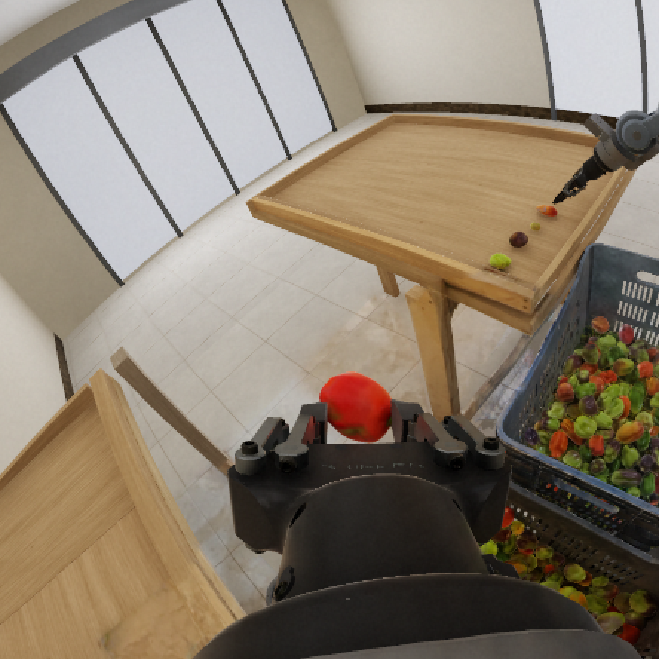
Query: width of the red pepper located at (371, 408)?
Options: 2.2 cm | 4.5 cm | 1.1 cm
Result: 4.5 cm
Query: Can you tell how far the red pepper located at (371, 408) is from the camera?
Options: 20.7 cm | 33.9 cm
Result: 20.7 cm
